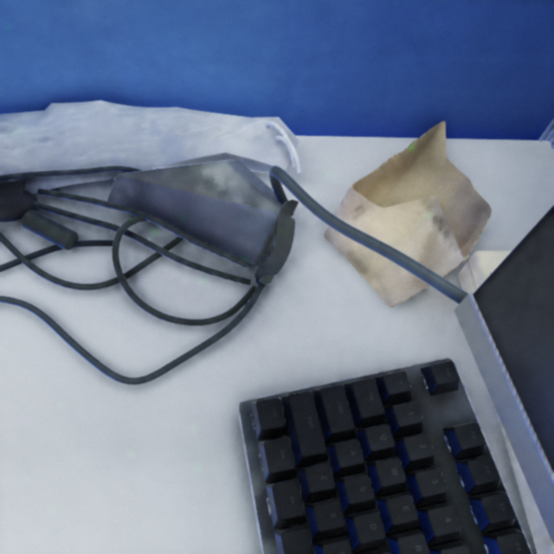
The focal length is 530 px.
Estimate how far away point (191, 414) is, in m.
0.332
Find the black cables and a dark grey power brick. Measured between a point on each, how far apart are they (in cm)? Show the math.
Black cables: at (23, 202), depth ≈ 38.2 cm
Dark grey power brick: at (221, 210), depth ≈ 36.2 cm
Offset across the image ≈ 14.5 cm
Depth offset = 38.2 - 36.2 = 2.0 cm
Straight-line distance = √(offset across the image² + depth offset²) = √(14.5² + 2.0²) = 14.6 cm
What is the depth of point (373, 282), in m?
0.393
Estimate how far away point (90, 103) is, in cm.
40.9
